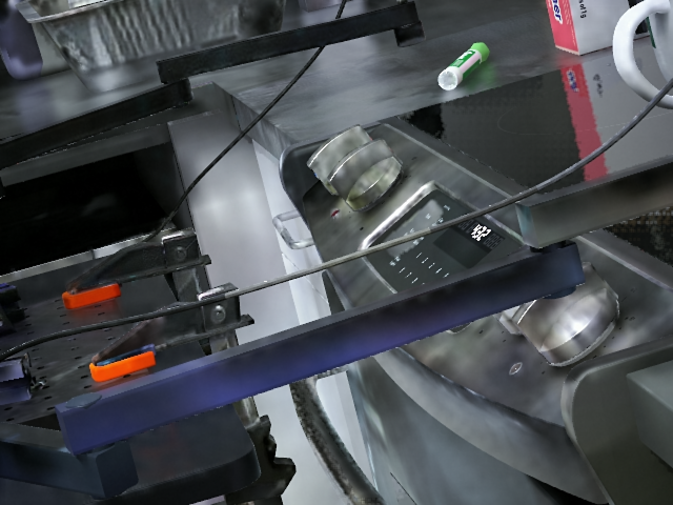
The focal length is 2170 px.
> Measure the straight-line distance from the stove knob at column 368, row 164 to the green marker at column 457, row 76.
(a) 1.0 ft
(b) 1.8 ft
(a)
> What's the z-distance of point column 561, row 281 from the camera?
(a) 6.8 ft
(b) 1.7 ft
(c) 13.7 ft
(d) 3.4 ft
(d)
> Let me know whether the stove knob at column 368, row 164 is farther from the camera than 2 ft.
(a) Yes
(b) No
(a)
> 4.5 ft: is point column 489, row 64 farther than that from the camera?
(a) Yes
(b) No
(a)
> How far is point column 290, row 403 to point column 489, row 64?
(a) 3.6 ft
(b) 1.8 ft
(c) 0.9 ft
(b)
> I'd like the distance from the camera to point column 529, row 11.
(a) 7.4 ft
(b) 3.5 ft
(a)
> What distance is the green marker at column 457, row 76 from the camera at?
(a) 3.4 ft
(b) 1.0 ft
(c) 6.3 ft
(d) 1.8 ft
(c)
